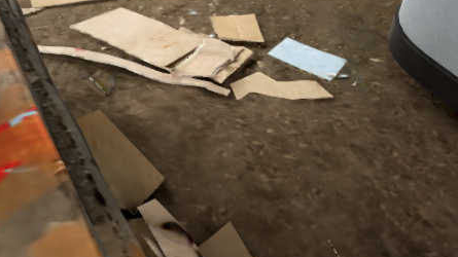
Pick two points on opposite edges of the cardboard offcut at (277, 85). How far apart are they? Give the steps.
True size ~ 14.5 cm
Endpoints: (230, 85), (321, 85)
Size in the image = 321 - 230 = 91 px
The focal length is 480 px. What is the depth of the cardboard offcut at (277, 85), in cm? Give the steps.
Distance from the camera = focal length * true size / size in the image = 480 * 14.5 / 91 = 76.5 cm
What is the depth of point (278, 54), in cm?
83.2
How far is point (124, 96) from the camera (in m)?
0.714
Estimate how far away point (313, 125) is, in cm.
68.1
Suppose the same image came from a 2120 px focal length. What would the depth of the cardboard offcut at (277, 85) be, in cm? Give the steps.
Distance from the camera = focal length * true size / size in the image = 2120 * 14.5 / 91 = 337.8 cm
